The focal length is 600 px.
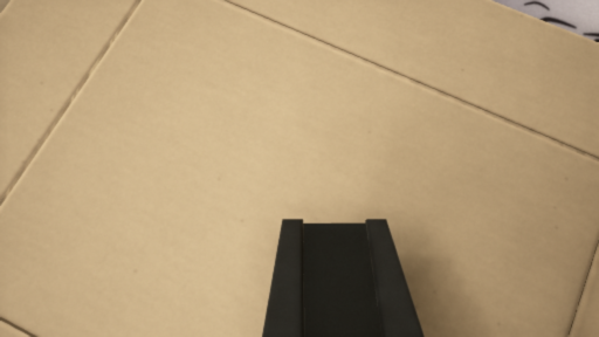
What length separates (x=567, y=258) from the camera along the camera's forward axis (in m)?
0.179

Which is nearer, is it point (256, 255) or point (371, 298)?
point (371, 298)

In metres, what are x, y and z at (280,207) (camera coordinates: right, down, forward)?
(-0.006, 0.012, 0.183)

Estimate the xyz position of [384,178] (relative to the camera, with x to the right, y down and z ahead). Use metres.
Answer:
(0.026, 0.003, 0.187)

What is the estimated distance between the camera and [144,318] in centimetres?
17.1

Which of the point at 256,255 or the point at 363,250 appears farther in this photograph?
the point at 256,255

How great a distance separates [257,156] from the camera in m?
0.189

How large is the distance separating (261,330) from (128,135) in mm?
75

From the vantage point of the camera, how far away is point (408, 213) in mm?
183

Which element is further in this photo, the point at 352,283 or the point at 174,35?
the point at 174,35

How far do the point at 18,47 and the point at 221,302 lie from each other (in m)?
0.110

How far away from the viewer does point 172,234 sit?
0.180 m

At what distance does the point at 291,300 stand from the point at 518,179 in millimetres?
105

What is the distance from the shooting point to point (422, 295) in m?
0.174

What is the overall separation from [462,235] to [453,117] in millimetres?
39

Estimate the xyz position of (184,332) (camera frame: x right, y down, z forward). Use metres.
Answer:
(-0.033, 0.047, 0.170)

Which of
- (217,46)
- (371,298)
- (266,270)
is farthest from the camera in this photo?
(217,46)

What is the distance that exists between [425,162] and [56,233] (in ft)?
0.377

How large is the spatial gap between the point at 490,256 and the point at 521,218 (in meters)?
0.016

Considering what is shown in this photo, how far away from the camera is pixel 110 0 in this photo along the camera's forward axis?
20.8cm

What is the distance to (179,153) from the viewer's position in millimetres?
189

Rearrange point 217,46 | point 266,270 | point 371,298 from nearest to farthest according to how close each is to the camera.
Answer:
1. point 371,298
2. point 266,270
3. point 217,46

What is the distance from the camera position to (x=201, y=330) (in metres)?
0.171

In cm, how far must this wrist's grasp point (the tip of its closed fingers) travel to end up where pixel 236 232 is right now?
5.2

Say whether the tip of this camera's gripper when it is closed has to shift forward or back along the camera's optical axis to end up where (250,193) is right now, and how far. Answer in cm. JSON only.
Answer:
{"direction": "forward", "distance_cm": 4.9}

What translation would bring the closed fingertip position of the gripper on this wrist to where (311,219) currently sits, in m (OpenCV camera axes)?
(-0.004, -0.006, 0.046)

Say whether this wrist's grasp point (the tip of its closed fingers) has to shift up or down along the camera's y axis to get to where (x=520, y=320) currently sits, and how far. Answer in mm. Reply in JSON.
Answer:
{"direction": "down", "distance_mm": 22}
